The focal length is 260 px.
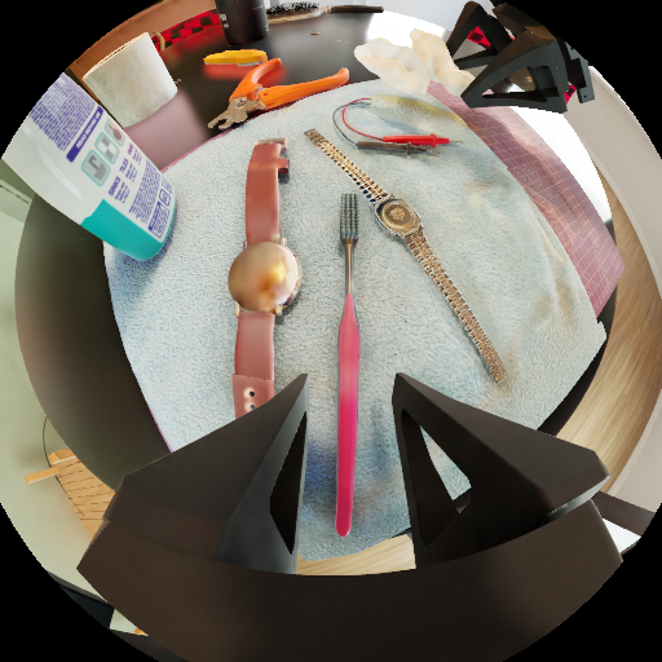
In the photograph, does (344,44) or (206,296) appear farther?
(344,44)

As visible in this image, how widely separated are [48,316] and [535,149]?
529 millimetres

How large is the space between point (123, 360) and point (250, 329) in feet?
0.36

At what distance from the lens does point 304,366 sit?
0.435 ft

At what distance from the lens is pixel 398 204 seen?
13.5cm

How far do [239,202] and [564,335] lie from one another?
0.797 ft

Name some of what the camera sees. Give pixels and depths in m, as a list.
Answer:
- pink handled toothbrush (353, 335): 0.121 m
- orange-handled clippers (246, 102): 0.151 m
- burgundy strap round watch (274, 282): 0.123 m
- black test probe (383, 148): 0.142 m
- metal watch (387, 213): 0.134 m
- white toilet paper roll (149, 106): 0.160 m

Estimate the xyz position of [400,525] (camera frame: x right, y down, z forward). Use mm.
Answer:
(42, 118, 120)

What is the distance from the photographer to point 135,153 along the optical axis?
8.9 cm

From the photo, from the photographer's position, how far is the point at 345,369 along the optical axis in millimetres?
119

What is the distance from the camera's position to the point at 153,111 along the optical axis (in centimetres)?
17.0

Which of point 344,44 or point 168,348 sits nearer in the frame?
point 168,348

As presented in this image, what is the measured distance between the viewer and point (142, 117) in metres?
0.17

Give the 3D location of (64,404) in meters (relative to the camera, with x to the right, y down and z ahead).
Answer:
(-0.240, 0.066, 0.134)

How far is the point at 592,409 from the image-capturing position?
2.758ft

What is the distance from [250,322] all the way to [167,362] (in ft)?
0.21

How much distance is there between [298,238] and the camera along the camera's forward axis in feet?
0.46

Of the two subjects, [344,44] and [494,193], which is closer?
[494,193]
